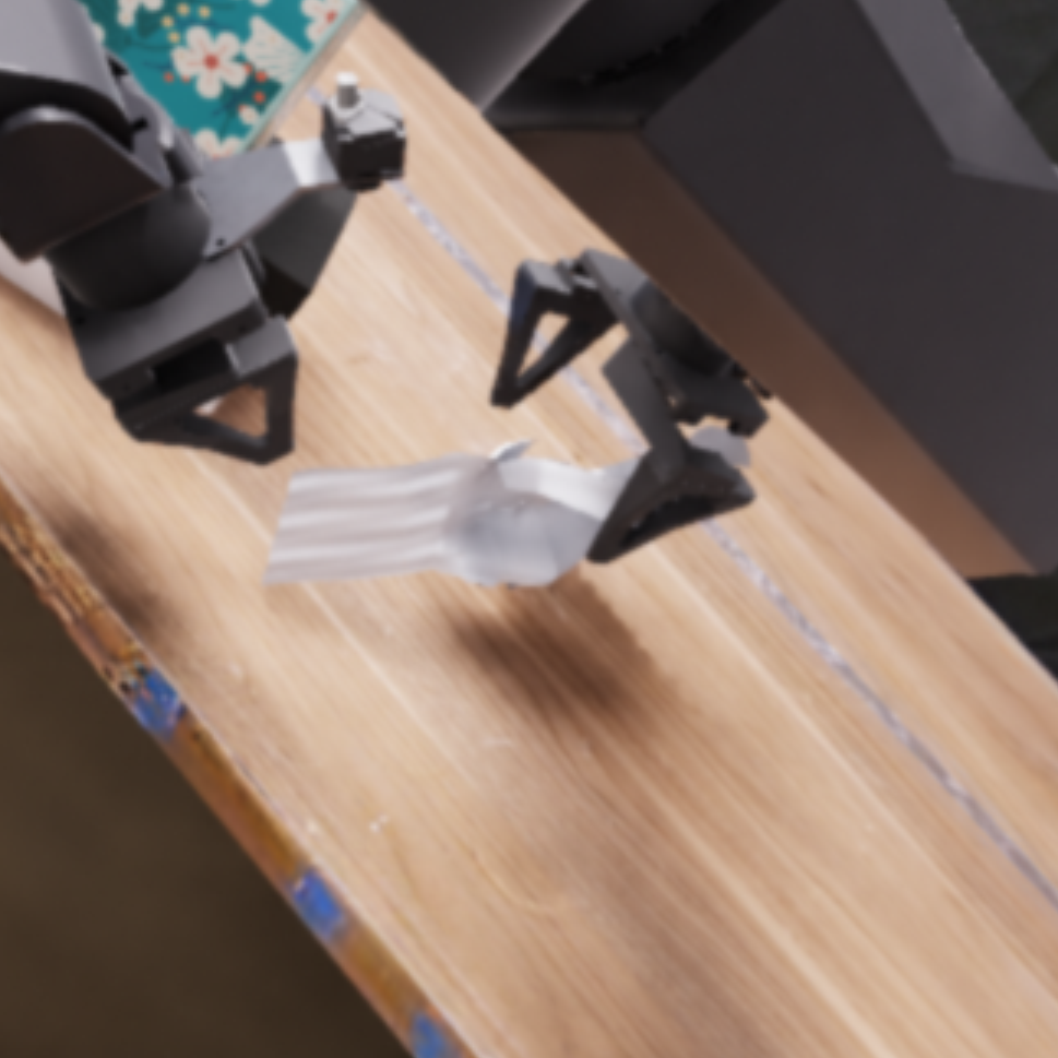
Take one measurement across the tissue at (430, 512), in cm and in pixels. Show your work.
True span ≈ 14.7 cm
Edges: (281, 511), (605, 515)
Span in the image = √((605 − 281)² + (515 − 511)²) = 324 px
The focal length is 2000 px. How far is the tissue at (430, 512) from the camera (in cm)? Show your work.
Distance = focal length × true span ÷ span in the image = 2000 × 14.7 ÷ 324 = 90.7 cm
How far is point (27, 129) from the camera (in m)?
0.625
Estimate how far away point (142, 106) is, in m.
0.692
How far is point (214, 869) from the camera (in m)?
1.988
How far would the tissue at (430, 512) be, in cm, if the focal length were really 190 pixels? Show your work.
Distance = focal length × true span ÷ span in the image = 190 × 14.7 ÷ 324 = 8.6 cm
